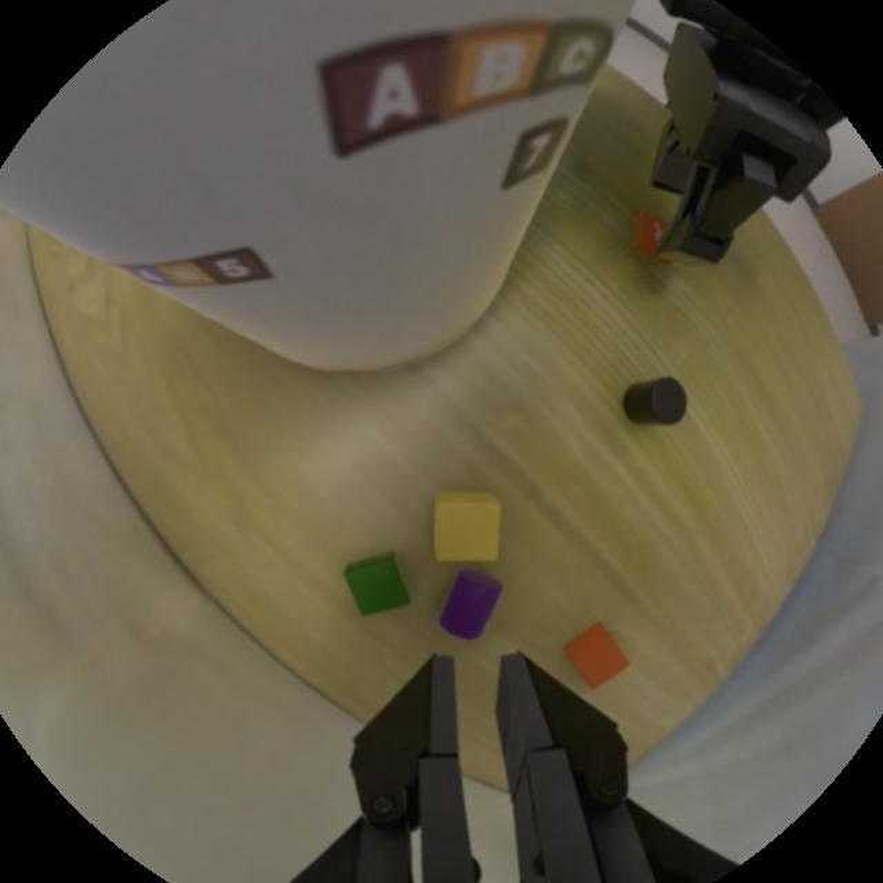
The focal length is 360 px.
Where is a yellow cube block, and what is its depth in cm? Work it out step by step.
Pixel: (457, 511)
Endpoints: (434, 526), (499, 526)
Apparent span = 499 − 434 = 65 px
True span ≈ 3.2 cm
Depth = focal length × true span / apparent span = 360 × 3.2 / 65 = 17.7 cm
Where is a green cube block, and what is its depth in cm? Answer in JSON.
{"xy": [377, 591], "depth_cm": 18.6}
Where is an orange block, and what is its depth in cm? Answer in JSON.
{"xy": [596, 664], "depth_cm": 19.0}
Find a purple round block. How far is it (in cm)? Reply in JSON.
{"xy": [468, 603], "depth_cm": 17.6}
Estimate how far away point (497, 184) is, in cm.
6.4
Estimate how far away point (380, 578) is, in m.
0.185
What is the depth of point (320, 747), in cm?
15.2
